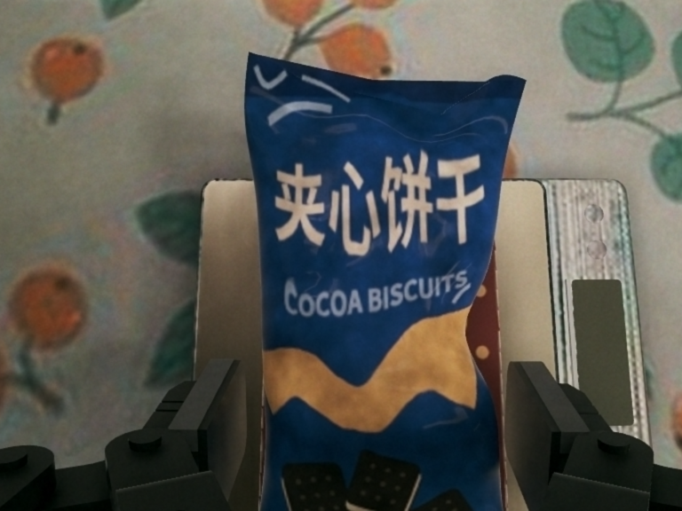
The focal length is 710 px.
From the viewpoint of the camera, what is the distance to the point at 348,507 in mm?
140

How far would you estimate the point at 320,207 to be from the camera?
152mm

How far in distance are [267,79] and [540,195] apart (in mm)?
86

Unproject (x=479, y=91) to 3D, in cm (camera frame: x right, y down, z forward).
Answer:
(3.2, -3.7, 16.0)

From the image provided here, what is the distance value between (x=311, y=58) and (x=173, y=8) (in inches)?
1.91

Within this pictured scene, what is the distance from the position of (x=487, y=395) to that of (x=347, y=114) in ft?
0.229

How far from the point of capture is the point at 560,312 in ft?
0.656

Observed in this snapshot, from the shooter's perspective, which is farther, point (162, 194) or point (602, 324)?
point (162, 194)

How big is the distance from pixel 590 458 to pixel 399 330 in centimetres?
4.7

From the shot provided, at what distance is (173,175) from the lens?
0.221 metres

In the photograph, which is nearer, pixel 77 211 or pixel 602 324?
pixel 602 324

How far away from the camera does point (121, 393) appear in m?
0.207

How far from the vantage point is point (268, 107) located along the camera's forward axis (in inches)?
6.38

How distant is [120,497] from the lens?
0.088 m

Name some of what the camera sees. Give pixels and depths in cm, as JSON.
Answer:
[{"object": "blue snack bag", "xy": [331, 192], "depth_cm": 15.4}]

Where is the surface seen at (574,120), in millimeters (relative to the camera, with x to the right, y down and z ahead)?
(75, -43, 224)

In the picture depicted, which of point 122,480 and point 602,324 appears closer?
point 122,480

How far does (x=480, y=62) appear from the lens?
0.747 ft
